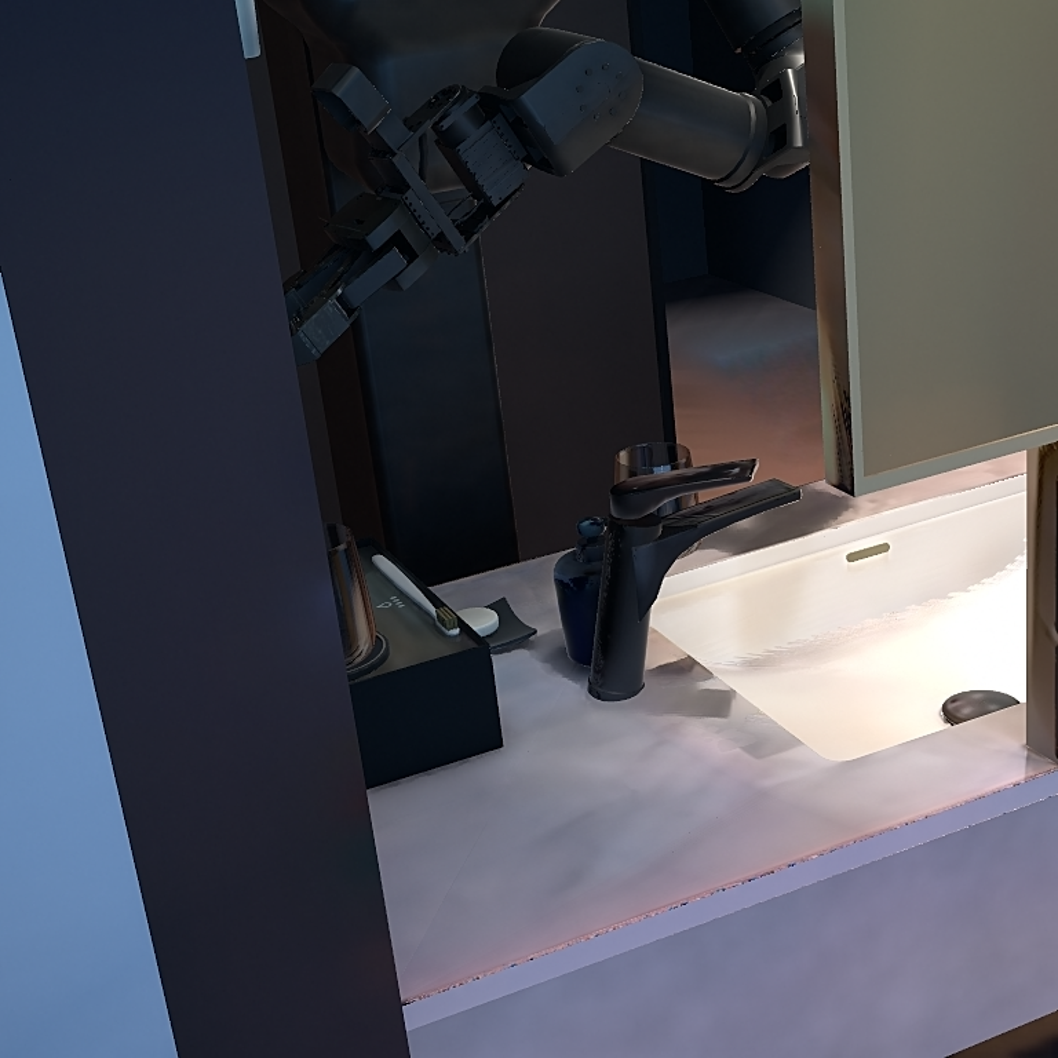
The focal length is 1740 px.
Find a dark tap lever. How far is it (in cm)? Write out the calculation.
Position in the image: (645, 492)
Opposite edges: (610, 505), (756, 458)
Size in the image = sqrt((756 - 610)^2 + (505 - 458)^2) = 153 px
True size: about 11.4 cm
Depth = focal length * true size / size in the image = 1740 * 11.4 / 153 = 129.6 cm
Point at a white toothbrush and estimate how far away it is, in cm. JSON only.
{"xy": [441, 613], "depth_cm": 131.0}
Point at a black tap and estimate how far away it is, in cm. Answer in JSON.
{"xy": [634, 576], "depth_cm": 131.6}
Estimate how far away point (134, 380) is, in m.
0.833
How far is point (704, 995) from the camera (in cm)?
111.7
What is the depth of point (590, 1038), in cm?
108.9
